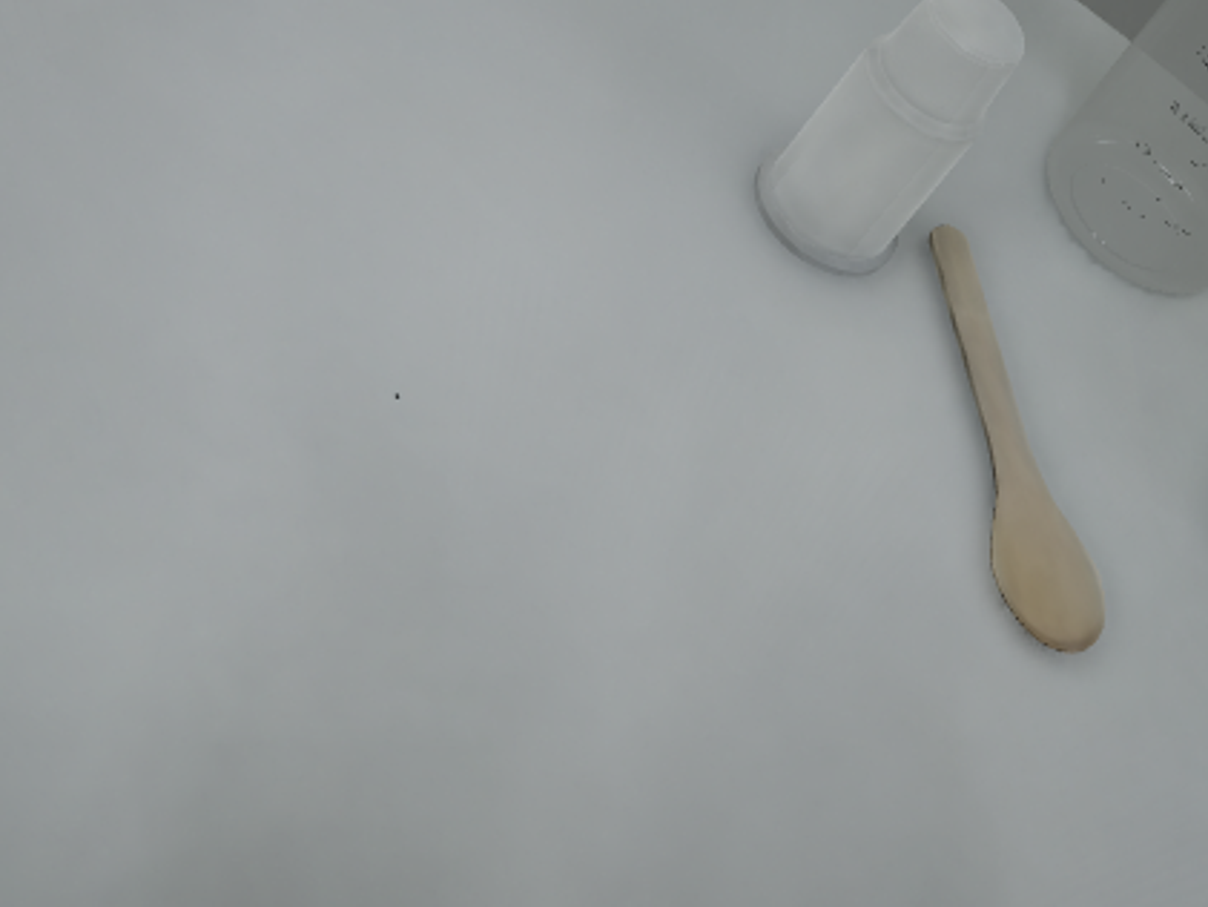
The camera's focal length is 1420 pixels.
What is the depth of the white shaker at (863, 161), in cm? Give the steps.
True size: about 5.5 cm
Endpoints: (792, 253), (919, 91)
Size in the image = sqrt((919 - 792)^2 + (253 - 91)^2) = 206 px
Distance = focal length * true size / size in the image = 1420 * 5.5 / 206 = 37.9 cm
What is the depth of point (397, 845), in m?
0.256
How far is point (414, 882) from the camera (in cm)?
25.4
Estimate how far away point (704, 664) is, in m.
0.302
